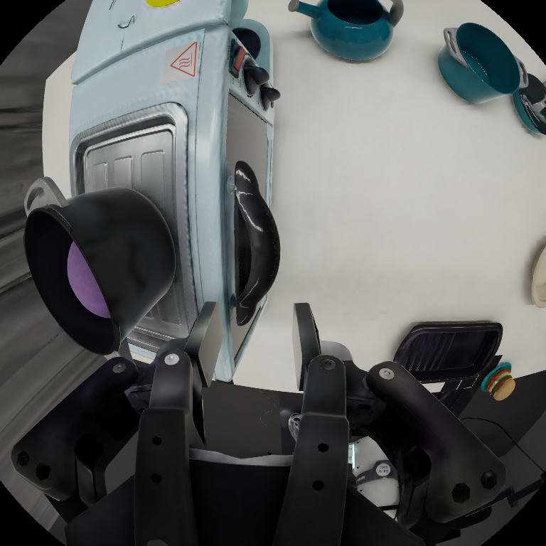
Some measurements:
straight-line distance the surface at (470,346) to the teal pot at (451,74) ... 49.7 centimeters.
farthest of the black ridged baking tray at (431,342) and the teal kettle at (334,29) ... The black ridged baking tray.
the teal pot at (451,74) observed depth ... 17.5 centimeters.
